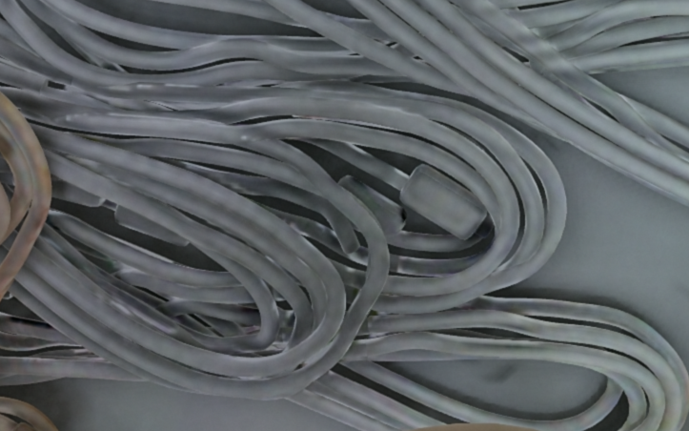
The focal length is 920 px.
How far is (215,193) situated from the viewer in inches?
6.61

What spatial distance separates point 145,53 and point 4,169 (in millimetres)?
33

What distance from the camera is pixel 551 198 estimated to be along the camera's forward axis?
175 mm

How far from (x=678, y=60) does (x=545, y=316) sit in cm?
6.0

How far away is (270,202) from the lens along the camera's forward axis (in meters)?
0.198

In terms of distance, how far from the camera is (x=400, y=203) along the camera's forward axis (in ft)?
0.638

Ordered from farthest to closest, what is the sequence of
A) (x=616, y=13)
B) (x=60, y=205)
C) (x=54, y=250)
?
1. (x=60, y=205)
2. (x=54, y=250)
3. (x=616, y=13)

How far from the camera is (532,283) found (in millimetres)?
199

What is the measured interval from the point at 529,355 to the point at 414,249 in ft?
0.104

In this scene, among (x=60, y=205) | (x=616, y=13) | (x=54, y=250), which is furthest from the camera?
(x=60, y=205)

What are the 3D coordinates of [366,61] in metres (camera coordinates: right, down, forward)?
(0.004, -0.029, 0.170)

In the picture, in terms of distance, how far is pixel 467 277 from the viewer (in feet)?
0.598

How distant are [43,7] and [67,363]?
7.5 cm

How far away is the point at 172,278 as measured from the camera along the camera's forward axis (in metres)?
0.187

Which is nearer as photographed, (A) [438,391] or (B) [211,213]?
(B) [211,213]

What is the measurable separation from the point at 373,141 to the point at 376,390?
0.071 meters

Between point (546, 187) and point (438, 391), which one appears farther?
point (438, 391)

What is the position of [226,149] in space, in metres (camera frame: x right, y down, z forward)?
(-0.022, -0.012, 0.172)

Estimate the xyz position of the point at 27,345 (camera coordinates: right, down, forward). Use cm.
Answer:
(-7.2, 3.0, 21.7)

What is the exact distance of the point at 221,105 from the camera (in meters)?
0.182

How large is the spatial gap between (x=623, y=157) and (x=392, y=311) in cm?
5.6

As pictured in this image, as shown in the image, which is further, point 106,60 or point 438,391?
point 438,391

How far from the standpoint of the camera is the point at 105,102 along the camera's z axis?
0.606 ft
